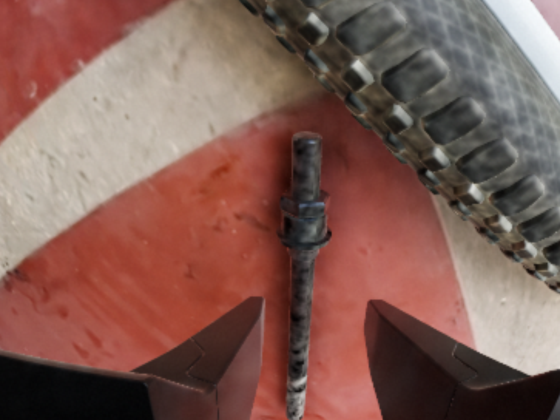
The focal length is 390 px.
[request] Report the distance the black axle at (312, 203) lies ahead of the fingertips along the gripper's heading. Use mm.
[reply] About 19mm along the axis.
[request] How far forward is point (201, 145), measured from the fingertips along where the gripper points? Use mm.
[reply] About 32mm.
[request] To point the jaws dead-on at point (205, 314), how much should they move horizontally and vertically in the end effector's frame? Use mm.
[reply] Go 42mm left and 25mm down.
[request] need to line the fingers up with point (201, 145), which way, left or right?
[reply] My answer: left.
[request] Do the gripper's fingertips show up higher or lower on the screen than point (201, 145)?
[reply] The gripper's fingertips are lower in the image.
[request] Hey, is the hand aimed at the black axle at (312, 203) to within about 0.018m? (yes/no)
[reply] No.
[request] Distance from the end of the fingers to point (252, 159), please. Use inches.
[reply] I estimate 2.2in.
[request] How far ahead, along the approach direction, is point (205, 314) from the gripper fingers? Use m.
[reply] Around 0.045m forward.
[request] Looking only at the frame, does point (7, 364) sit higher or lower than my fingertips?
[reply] In the frame, point (7, 364) appears lower than the fingertips.
